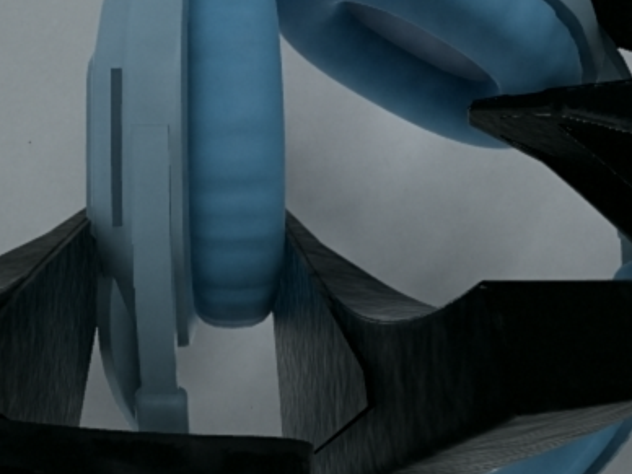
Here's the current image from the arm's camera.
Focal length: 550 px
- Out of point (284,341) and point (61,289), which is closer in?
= point (61,289)
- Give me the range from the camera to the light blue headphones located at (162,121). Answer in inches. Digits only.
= 4.2
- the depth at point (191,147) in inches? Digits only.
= 4.3
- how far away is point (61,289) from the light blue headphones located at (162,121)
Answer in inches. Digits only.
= 1.6
